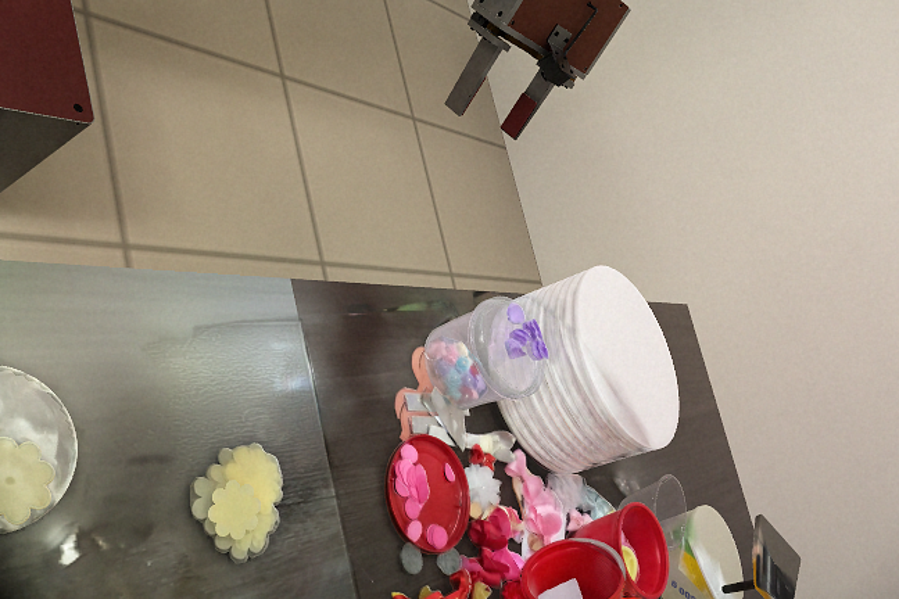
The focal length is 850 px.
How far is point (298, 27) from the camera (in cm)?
201.5
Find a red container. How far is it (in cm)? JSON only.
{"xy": [580, 580], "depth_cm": 86.5}
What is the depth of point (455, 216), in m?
2.311
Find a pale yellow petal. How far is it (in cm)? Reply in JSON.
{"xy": [235, 504], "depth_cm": 57.5}
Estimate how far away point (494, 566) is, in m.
0.774
